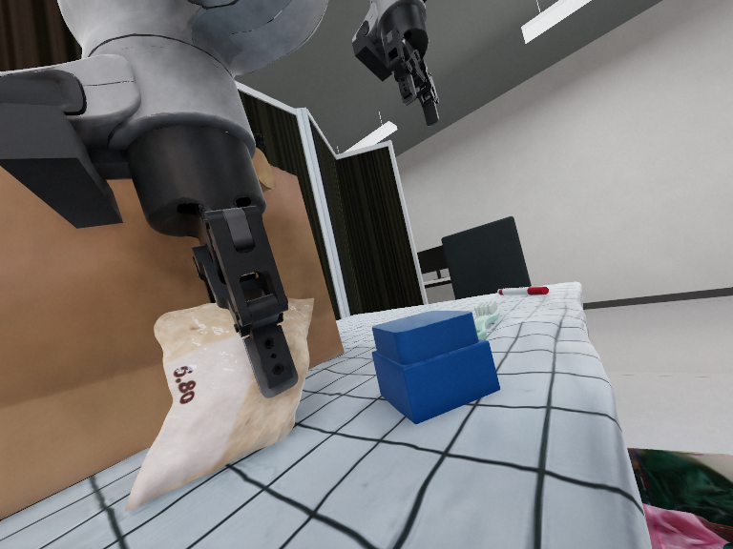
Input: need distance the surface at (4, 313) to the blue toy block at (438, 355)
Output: 27.9 cm
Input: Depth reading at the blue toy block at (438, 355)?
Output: 16.2 cm
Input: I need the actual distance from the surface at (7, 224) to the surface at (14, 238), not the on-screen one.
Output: 1.0 cm
